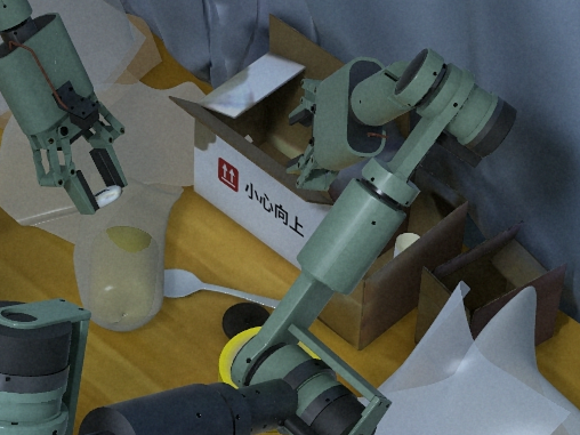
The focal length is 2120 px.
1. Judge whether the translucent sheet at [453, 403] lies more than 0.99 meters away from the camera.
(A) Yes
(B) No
(A) Yes
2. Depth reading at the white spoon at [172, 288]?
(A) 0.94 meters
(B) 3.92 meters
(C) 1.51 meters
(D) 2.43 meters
(D) 2.43 meters
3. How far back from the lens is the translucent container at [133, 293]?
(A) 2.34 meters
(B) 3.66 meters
(A) 2.34 meters
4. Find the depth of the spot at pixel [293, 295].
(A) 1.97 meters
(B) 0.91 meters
(A) 1.97 meters
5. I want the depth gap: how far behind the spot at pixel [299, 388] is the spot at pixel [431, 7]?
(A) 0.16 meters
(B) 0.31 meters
(B) 0.31 meters
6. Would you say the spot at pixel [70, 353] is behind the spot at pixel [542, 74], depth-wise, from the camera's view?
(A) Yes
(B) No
(B) No
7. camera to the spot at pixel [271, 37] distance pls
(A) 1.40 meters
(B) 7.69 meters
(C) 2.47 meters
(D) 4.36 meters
(C) 2.47 meters
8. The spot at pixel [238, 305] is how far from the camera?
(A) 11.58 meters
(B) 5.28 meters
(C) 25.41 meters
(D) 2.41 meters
(D) 2.41 meters
